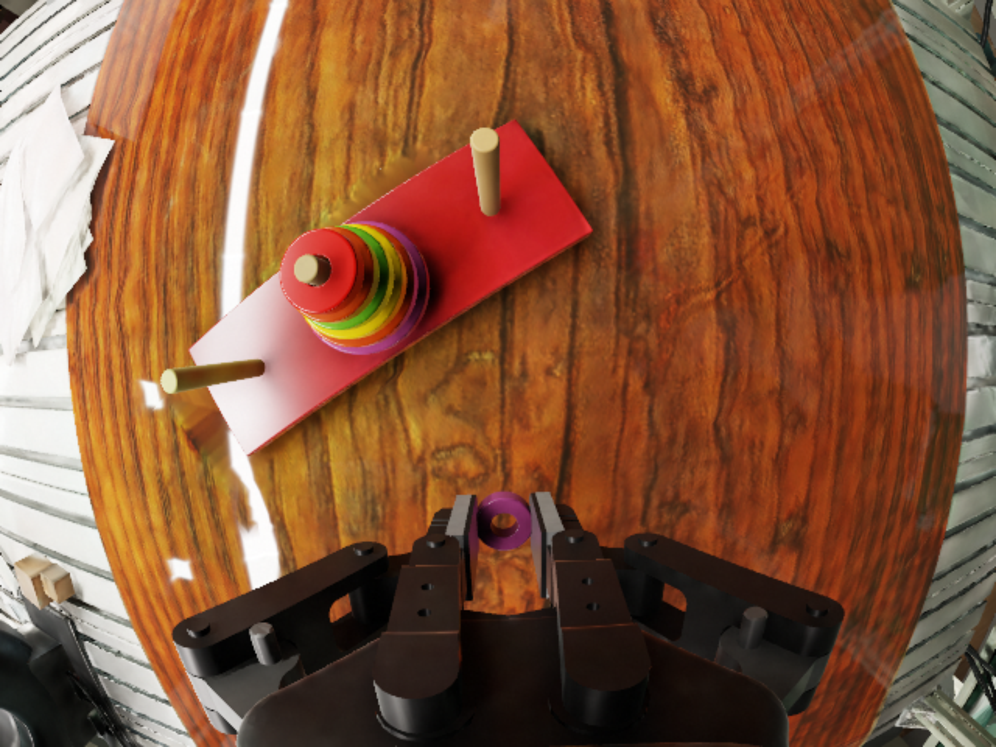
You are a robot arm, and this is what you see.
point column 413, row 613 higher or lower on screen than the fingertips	lower
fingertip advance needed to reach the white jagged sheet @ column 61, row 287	3.4 centimeters
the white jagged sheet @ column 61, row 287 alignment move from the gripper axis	26.8 centimeters to the left, 10.3 centimeters up
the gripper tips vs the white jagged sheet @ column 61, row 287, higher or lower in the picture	lower
